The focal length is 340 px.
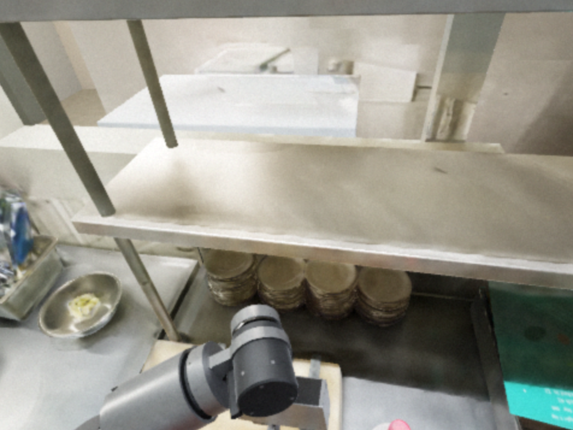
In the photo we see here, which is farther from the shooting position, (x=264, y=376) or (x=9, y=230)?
(x=9, y=230)

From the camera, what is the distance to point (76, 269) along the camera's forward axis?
113.9 centimetres

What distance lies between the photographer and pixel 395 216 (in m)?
0.544

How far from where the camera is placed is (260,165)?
2.257 ft

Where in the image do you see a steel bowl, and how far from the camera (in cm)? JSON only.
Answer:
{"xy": [81, 295], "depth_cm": 101.0}

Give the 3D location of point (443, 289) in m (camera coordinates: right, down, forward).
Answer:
(0.449, 0.213, 0.953)

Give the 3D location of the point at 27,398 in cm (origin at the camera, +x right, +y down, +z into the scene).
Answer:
(-62.6, 44.2, 82.2)

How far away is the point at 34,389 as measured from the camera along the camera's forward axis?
0.836 meters

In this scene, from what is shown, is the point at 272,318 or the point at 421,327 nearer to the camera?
the point at 272,318

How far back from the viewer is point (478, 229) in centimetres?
50.9

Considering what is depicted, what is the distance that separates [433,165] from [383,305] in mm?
379

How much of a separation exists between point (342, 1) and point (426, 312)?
0.857m

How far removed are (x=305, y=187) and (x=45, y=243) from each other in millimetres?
941

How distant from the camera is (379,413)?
74.4cm

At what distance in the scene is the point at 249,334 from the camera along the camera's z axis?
376 mm

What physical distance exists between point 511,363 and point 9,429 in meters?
1.111

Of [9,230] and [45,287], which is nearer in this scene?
[9,230]

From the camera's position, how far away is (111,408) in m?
0.377
